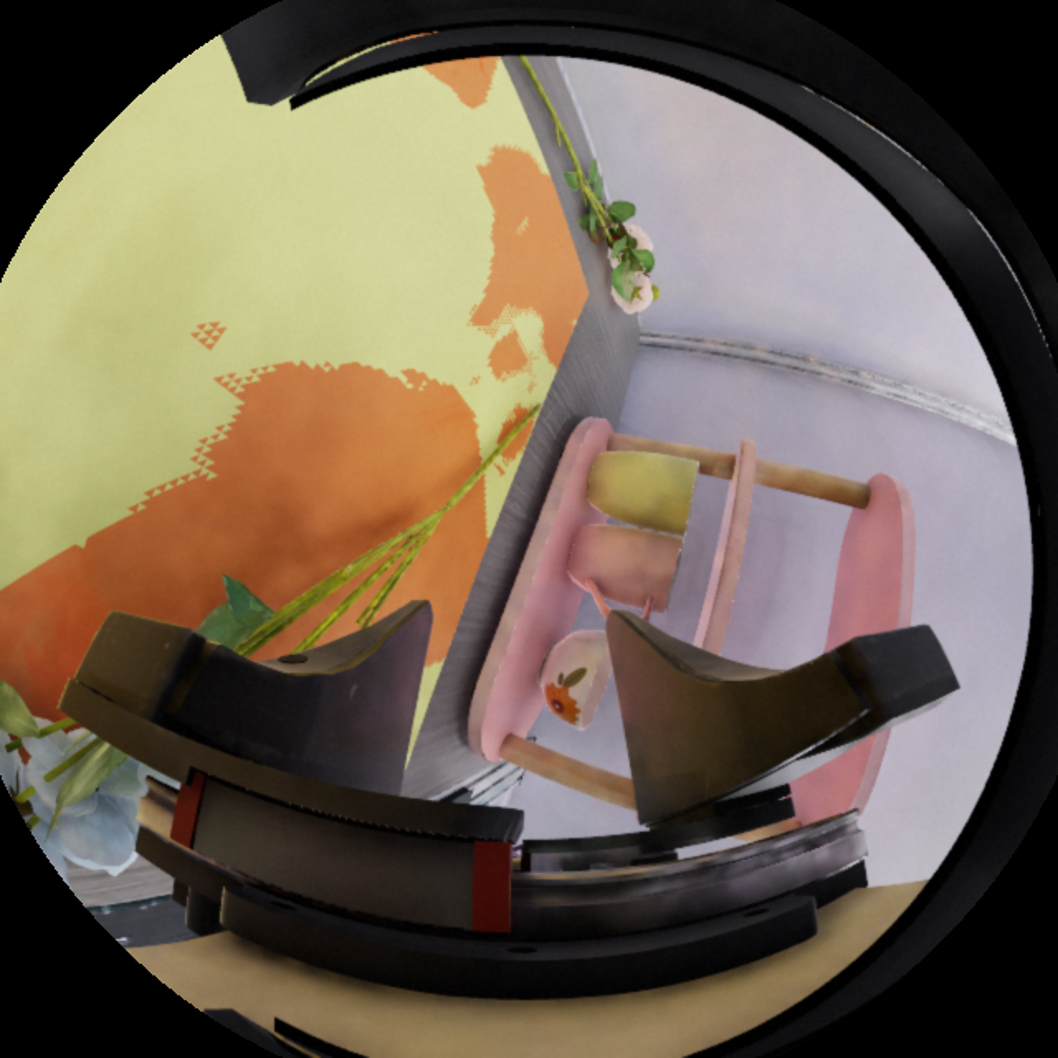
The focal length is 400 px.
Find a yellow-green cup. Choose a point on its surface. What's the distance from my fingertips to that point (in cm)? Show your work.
Where the fingertips would meet: at (518, 601), depth ≈ 14.1 cm
Yellow-green cup: at (671, 483), depth ≈ 36.9 cm
Forward = object depth - fingertip depth = 36.9 - 14.1 = 22.8 cm
Right of the fingertips ≈ 14.2 cm
Down from the fingertips ≈ -6.9 cm
Total distance = √(forward² + right² + down²) = √(22.8² + 14.2² + (-6.9)²) = 27.7 cm
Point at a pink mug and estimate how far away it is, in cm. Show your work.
Location: (620, 564)
Opposite edges: (617, 602), (629, 527)
Apparent span = √((629 - 617)² + (602 - 527)²) = 76 px
Actual span ≈ 7.7 cm
Depth = focal length · actual span / apparent span = 400 · 7.7 / 76 = 40.5 cm
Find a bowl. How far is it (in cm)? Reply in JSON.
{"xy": [579, 693], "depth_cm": 36.5}
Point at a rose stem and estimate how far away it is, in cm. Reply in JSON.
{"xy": [625, 276], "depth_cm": 41.4}
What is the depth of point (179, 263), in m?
0.08
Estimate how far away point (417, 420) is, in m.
0.21
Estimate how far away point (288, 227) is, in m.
0.11
